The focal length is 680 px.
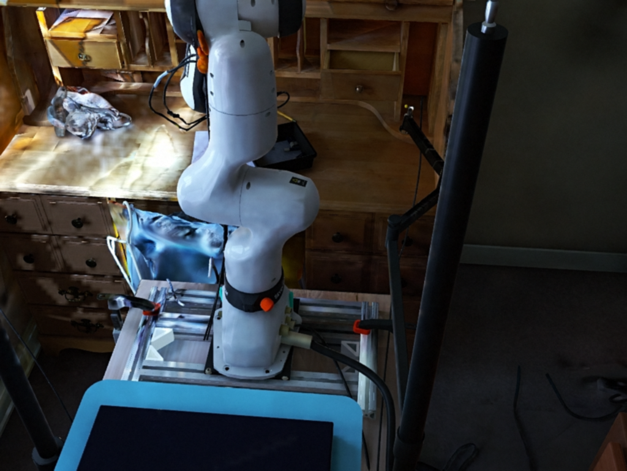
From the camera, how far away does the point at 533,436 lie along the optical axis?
2.11 metres

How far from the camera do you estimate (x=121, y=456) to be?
98.2 centimetres

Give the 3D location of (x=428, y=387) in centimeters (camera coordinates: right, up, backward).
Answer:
(15.4, -20.2, -90.8)

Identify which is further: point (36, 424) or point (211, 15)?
point (36, 424)

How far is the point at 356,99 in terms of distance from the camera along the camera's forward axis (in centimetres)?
179.7

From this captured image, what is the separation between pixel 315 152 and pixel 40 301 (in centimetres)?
101.0

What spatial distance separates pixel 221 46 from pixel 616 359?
6.197ft

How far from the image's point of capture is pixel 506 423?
2147 mm

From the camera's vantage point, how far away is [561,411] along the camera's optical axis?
217.8 centimetres

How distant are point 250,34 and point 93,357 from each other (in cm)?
163.1

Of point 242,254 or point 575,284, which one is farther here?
point 575,284

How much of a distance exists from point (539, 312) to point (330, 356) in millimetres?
1372

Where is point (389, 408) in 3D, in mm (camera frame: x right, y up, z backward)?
(142, -326, -1284)

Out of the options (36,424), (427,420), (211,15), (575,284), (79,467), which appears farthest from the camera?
(575,284)

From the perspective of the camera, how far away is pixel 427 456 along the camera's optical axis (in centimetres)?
206.6

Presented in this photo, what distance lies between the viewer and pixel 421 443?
3.287 feet

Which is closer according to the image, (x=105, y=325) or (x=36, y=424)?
(x=36, y=424)

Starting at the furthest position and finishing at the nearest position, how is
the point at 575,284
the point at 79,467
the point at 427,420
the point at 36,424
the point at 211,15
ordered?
1. the point at 575,284
2. the point at 427,420
3. the point at 36,424
4. the point at 211,15
5. the point at 79,467

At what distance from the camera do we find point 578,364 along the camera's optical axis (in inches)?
90.87

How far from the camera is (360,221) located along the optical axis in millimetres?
1779

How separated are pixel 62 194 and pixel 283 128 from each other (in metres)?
0.62

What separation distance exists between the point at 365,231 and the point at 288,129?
37.0 centimetres

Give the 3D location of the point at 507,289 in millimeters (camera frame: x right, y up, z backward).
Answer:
(729, -203, -2554)
